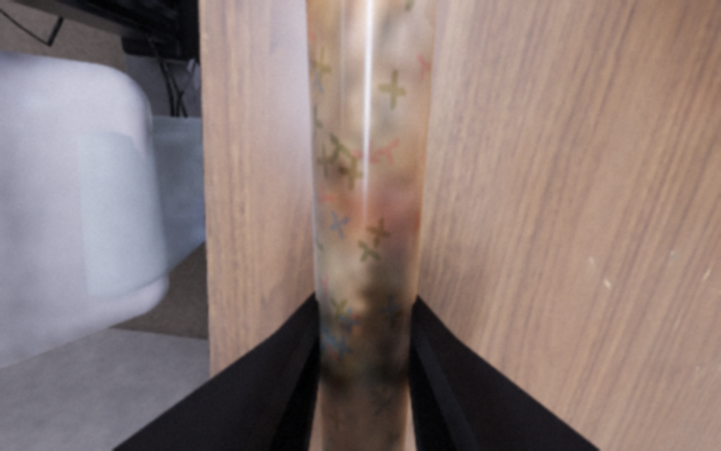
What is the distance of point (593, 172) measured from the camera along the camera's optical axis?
16.6 centimetres

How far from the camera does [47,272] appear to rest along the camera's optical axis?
34.1 centimetres

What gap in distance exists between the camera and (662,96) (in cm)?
15.4

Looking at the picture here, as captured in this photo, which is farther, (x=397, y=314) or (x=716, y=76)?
(x=716, y=76)

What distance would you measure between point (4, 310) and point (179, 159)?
249mm

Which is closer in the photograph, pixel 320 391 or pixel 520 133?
pixel 320 391

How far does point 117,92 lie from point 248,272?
0.31 meters

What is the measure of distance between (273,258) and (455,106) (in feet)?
0.40

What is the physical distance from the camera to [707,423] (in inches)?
8.54

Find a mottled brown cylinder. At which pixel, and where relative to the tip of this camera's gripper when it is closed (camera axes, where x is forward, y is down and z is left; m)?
(371, 305), offset (-0.026, -0.006, -0.001)

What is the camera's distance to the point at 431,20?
0.08 m

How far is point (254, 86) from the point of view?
0.509ft

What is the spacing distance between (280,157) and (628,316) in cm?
21.6

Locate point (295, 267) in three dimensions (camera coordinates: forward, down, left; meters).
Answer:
(0.185, 0.023, 0.037)

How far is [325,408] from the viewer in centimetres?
10.9

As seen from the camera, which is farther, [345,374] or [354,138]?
[345,374]

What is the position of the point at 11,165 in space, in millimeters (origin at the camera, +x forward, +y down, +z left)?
(301, -55, 319)

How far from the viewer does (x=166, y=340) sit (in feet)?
3.99
